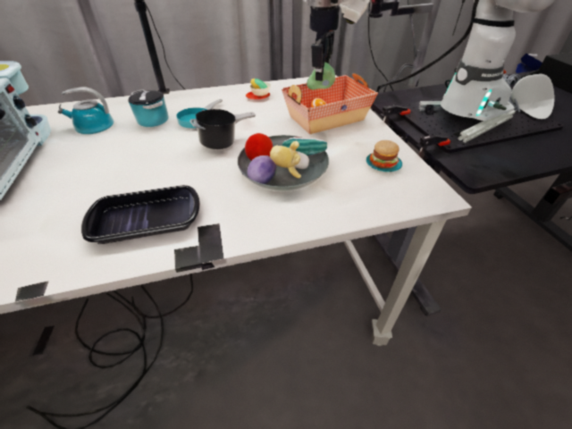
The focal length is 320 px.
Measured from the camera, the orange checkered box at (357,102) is 101 cm away.
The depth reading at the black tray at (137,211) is 76 cm.
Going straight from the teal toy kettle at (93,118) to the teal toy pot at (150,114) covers 18 cm.
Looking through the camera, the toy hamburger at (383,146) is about 85 cm away.
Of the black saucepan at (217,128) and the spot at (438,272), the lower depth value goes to the black saucepan at (217,128).
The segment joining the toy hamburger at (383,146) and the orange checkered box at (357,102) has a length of 24 cm.
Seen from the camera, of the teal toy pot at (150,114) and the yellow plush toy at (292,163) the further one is the teal toy pot.
